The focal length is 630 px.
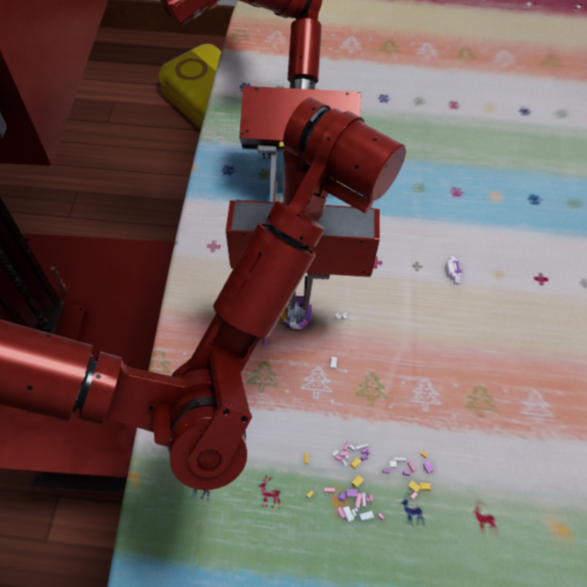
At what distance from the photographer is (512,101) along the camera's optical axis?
1095mm

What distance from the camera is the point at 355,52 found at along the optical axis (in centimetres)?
115.3

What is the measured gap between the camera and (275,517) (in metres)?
0.729

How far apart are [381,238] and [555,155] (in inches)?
13.34

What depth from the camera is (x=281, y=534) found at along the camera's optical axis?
2.363 feet

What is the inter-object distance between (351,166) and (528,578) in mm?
502

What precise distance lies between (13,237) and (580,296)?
94.5 cm

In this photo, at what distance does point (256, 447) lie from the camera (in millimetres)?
771

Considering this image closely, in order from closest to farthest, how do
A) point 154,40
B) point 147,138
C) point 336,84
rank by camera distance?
point 336,84 < point 147,138 < point 154,40

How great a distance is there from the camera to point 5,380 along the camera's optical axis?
486 mm

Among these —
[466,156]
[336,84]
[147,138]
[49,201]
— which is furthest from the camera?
[147,138]

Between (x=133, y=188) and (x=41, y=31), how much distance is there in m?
1.357

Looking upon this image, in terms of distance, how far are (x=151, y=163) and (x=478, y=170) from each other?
1.258 meters

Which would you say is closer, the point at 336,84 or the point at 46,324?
the point at 336,84

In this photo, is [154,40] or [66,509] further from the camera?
[154,40]

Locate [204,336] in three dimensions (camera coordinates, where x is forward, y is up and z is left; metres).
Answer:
(0.592, -0.041, 0.084)

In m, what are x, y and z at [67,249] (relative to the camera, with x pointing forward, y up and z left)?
(1.498, 0.106, 0.539)

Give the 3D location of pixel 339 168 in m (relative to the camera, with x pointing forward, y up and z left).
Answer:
(0.531, 0.105, -0.039)

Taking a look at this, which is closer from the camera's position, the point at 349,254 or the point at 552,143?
the point at 349,254

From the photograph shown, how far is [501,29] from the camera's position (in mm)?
1194

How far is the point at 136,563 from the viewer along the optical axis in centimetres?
70.1

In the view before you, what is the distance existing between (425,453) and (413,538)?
10.0 cm

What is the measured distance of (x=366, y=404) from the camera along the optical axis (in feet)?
2.634
